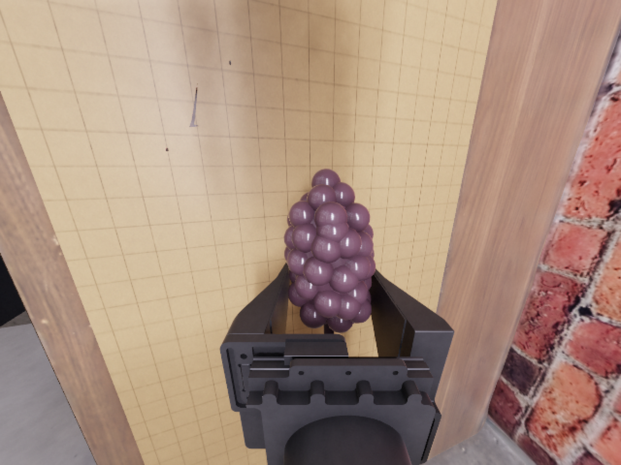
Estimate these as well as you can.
> From the camera, how far is the spot at pixel <608, 14>? (Unit: inches) Number only.
11.3
> Estimate the camera's range to the spot at pixel <208, 438>. (Unit: inches) Number only.
10.5
> Could you tell me how far apart the spot at pixel <608, 14> and the spot at pixel <506, 257> really are? (Unit: inches) Number only.
14.6
> In this picture, how far from the camera is the spot at pixel <506, 257>? (Unit: inches) Number only.
14.5
> which of the spot at pixel <212, 406> and the spot at pixel <517, 392> does the camera see from farther away
spot at pixel <517, 392>
> Can you tell me whether the spot at pixel <559, 28> or the spot at pixel <539, 167> is closer to the camera?
spot at pixel <559, 28>
> For the log: distance between the spot at pixel <517, 392> and the spot at pixel <208, 438>? (Unit: inches) Number only.
25.3
